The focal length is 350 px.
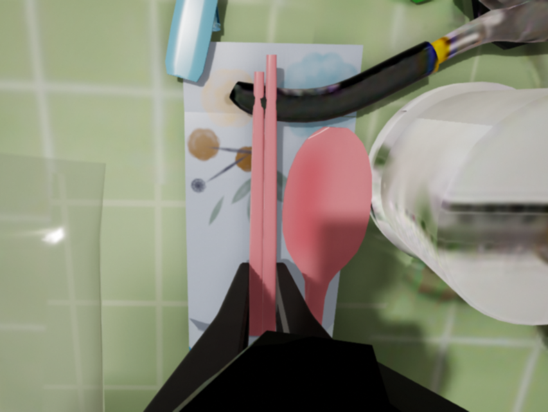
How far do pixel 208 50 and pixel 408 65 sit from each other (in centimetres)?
6.5

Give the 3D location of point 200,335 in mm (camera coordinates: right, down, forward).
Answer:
(-30, 52, 141)

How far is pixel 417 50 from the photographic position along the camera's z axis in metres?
0.11

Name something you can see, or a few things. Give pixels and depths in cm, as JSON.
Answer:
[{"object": "pink spoon", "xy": [344, 187], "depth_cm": 13.0}, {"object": "pink chopstick", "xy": [254, 318], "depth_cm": 13.8}, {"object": "black pliers", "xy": [415, 68], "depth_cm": 11.1}]

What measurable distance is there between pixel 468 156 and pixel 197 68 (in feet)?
0.27

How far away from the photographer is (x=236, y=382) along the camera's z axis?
20mm

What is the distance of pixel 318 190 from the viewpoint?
0.13 m

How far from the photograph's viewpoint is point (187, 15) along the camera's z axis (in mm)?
109

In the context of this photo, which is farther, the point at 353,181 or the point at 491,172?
the point at 353,181

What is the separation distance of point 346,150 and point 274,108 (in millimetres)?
31

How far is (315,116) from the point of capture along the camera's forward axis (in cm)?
11.5

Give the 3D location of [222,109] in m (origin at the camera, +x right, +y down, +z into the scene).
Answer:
(-0.019, -0.034, 0.125)

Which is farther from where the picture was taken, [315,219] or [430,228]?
[315,219]

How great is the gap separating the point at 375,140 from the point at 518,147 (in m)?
0.05

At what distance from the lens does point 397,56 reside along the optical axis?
11.3cm

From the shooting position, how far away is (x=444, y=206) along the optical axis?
0.286 feet

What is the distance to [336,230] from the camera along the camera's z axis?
135 mm
